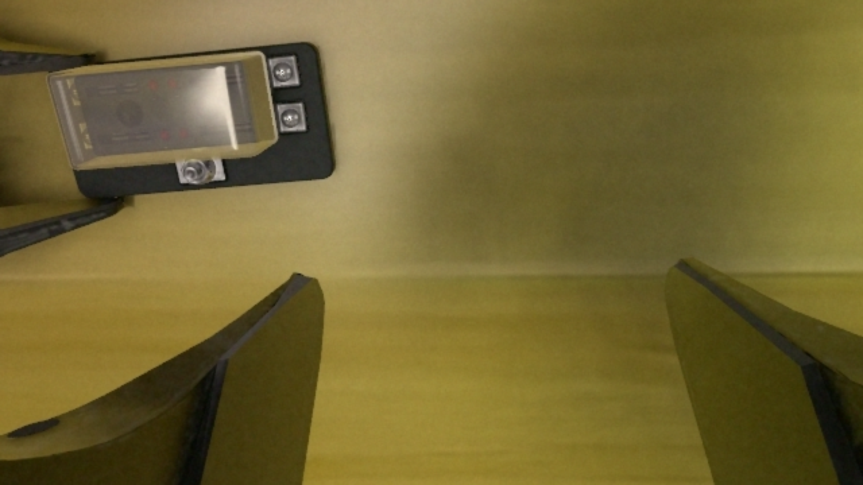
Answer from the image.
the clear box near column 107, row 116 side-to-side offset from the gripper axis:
Left: 11.7 cm.
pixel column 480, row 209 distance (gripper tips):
11.5 cm.
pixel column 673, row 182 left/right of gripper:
Right.
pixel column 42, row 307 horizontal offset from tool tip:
Left: 17.9 cm.
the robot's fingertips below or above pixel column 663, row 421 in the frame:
Above.
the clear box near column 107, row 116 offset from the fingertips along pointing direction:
7.7 cm.
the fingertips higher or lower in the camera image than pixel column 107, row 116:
Lower.
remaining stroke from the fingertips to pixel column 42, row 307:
6.1 cm.
